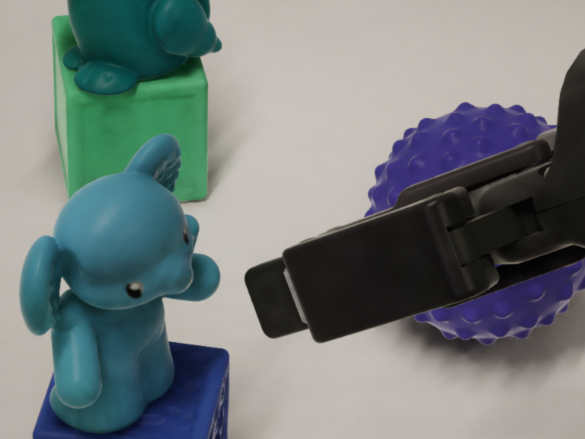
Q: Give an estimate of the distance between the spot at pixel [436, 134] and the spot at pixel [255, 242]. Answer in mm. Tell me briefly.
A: Somewhere around 106 millimetres.
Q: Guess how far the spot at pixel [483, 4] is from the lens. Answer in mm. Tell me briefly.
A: Close to 1098 millimetres.
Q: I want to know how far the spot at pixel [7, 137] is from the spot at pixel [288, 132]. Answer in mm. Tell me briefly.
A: approx 113 millimetres
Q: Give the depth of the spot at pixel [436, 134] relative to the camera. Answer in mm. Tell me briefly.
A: About 886 millimetres from the camera.
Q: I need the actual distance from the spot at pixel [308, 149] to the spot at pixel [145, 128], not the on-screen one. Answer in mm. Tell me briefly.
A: It's about 83 millimetres.
